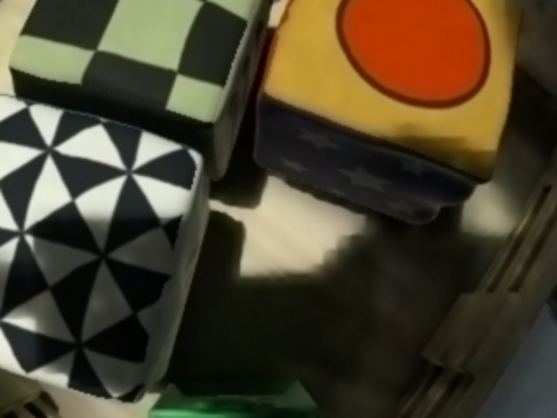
Of the spot at (26, 237) and the spot at (350, 333), the one farther from the camera is the spot at (350, 333).
From where the picture was taken, the spot at (378, 284) is about 22 centimetres away.
For the yellow picture cube @ (432, 61) versus the spot at (265, 249), the deeper object is the spot at (265, 249).
By my estimate, the spot at (486, 248) is 23 centimetres from the camera.
From the viewpoint of this photo, the spot at (345, 274) is 22 centimetres away.
In this image, the depth of the spot at (21, 44) is roughly 14 centimetres.
